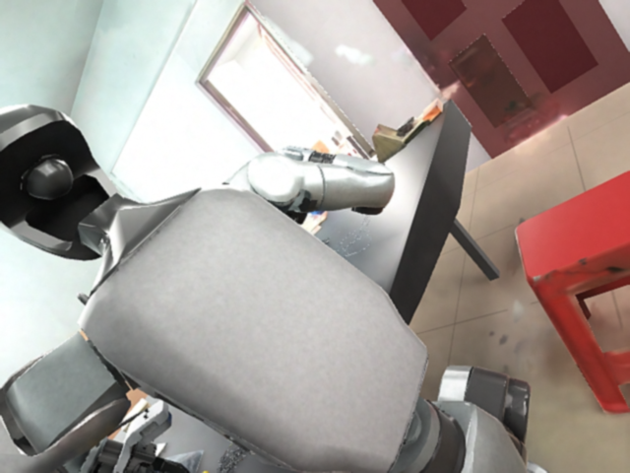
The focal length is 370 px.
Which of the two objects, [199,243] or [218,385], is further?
[199,243]

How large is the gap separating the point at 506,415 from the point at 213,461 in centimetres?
50.9

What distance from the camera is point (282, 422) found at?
0.284 meters

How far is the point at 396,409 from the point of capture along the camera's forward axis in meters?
0.324

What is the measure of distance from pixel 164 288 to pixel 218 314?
47 mm

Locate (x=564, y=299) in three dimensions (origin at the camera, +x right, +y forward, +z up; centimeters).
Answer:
(58.9, 86.5, -14.8)

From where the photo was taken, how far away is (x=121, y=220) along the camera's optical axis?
33.4 centimetres

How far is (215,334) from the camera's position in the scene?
0.291m

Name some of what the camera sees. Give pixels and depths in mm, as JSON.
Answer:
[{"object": "red stool", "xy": [583, 262], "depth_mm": 811}]

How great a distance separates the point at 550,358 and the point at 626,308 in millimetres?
270

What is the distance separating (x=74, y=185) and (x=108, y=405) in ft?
0.793

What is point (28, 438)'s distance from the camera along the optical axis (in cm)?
27.9

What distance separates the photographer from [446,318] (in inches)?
67.80

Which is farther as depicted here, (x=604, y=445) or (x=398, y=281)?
(x=604, y=445)

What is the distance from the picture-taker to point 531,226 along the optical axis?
1029mm

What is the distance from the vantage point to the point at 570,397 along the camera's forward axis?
1.066 m

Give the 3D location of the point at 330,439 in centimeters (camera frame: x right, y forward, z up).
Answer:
(1.2, 29.1, -16.1)

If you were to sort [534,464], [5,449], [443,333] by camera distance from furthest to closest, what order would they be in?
[443,333], [534,464], [5,449]
